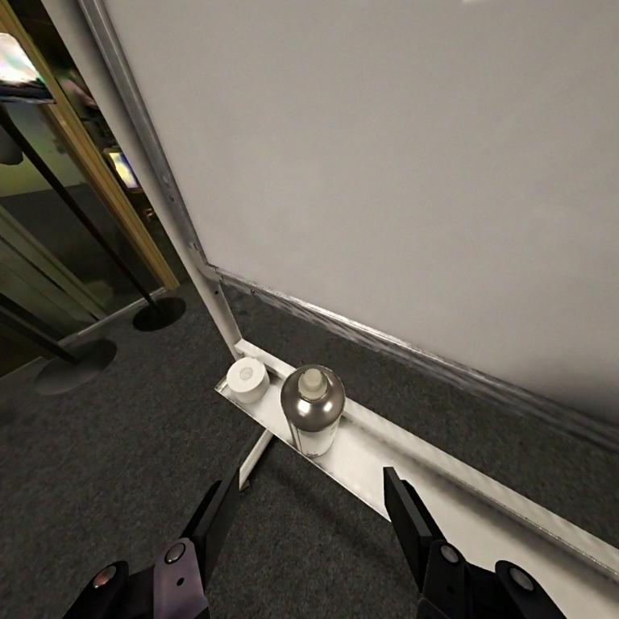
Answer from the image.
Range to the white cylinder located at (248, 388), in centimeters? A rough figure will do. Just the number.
29
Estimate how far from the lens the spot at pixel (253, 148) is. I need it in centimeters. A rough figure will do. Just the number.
11
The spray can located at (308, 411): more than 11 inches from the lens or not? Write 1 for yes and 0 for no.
0
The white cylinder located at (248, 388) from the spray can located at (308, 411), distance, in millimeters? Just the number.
160
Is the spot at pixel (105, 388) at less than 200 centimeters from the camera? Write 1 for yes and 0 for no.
1
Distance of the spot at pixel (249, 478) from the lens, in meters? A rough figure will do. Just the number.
0.75
